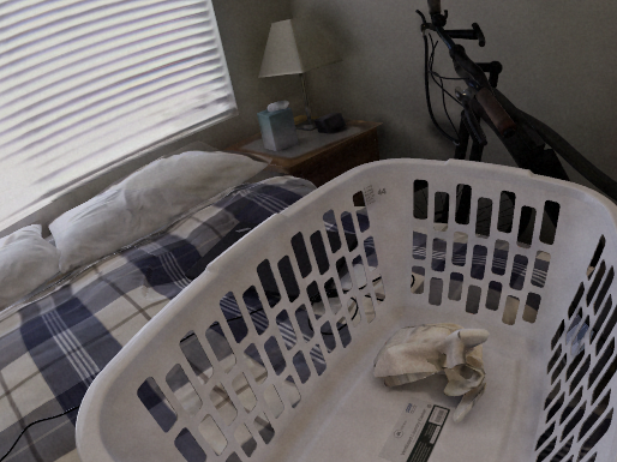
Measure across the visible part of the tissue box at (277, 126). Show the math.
True size ≈ 18.5 cm
Endpoints: (272, 103), (282, 148)
Apparent size = √((282 − 272)² + (148 − 103)²) = 46 px
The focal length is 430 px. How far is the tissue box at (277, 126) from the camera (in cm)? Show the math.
Depth = focal length × true size ÷ apparent size = 430 × 18.5 ÷ 46 = 172.9 cm
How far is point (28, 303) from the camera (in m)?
0.964
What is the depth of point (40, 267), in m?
1.026
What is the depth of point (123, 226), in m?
1.141
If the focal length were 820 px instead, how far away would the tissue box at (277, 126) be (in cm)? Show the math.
Depth = focal length × true size ÷ apparent size = 820 × 18.5 ÷ 46 = 329.8 cm
